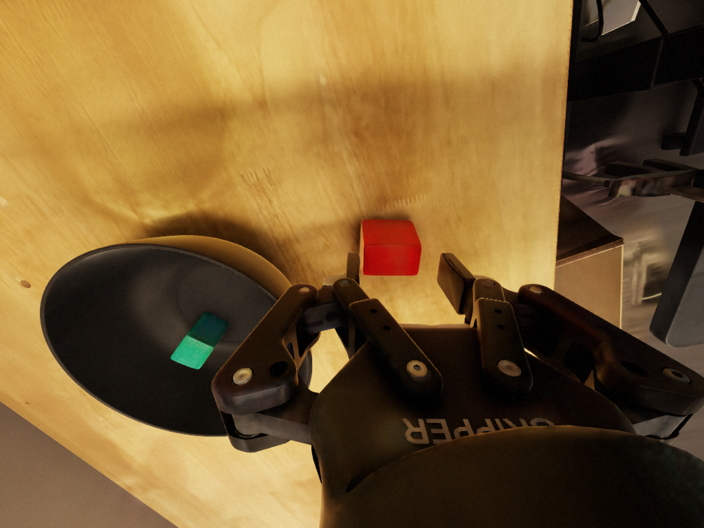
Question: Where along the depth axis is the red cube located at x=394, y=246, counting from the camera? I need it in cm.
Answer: 17.1

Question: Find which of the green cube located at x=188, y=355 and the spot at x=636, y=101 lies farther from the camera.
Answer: spot at x=636, y=101

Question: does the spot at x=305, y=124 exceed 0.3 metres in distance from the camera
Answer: no

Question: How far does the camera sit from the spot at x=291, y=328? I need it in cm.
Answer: 9.3

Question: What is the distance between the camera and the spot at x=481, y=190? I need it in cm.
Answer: 18.7

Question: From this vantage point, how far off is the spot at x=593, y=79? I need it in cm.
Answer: 55.8

